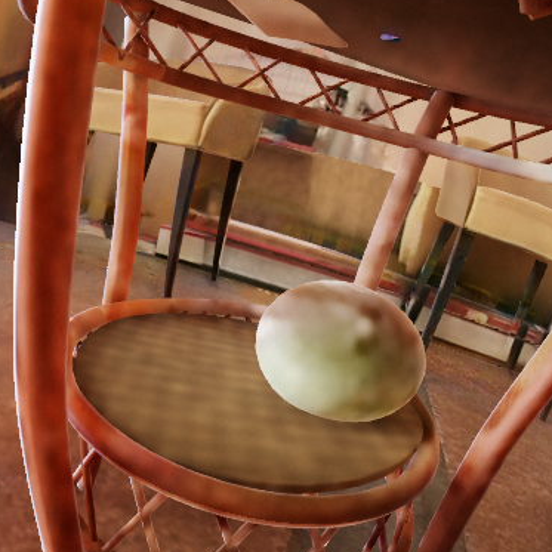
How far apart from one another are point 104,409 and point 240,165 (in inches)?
43.00

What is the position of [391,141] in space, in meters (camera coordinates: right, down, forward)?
(0.109, -0.134, 0.408)

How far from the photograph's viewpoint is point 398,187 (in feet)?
1.296

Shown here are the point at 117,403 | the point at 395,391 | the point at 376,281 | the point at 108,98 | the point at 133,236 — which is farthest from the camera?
the point at 108,98

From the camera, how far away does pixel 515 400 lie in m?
0.204

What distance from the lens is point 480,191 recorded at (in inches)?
35.89

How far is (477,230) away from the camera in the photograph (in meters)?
0.930

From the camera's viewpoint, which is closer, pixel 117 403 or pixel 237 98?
pixel 117 403

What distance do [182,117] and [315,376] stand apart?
0.902m

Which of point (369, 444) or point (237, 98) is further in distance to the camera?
point (237, 98)

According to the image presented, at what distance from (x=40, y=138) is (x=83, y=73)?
24 mm

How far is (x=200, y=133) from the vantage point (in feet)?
3.249

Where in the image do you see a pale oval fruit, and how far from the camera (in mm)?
[339,349], 238 mm

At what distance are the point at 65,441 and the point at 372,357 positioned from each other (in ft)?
0.540

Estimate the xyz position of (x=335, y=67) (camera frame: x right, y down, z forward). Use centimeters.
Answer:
(6.0, -23.6, 45.4)

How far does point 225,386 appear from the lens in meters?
0.271

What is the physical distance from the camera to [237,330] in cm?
39.3

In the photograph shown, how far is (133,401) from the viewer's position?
0.745ft
